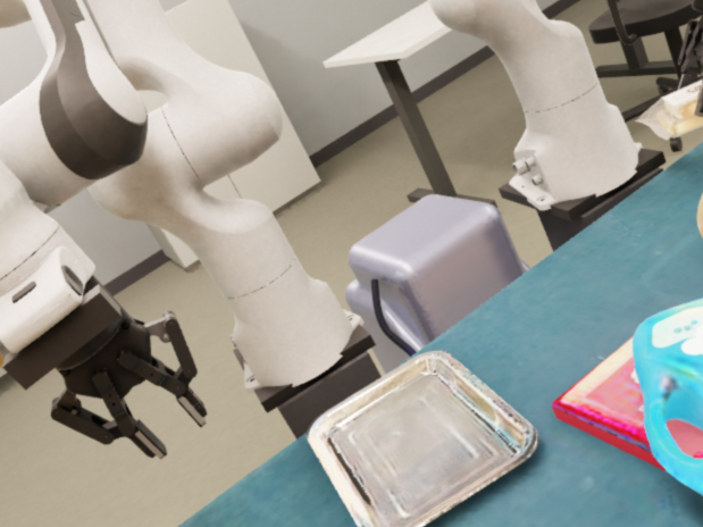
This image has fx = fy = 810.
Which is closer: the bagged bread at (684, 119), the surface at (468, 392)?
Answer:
The surface at (468, 392) is closest.
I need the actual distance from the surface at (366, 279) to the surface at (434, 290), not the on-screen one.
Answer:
Estimated: 5.8 inches.
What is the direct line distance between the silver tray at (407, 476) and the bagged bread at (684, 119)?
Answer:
I get 22.5 inches.
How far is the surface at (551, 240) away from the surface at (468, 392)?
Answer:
Best guess: 18.8 inches.
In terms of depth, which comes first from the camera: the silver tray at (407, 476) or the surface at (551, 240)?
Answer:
The silver tray at (407, 476) is nearer the lens.
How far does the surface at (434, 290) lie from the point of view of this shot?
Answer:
The camera is 47.8 inches from the surface at (434, 290).
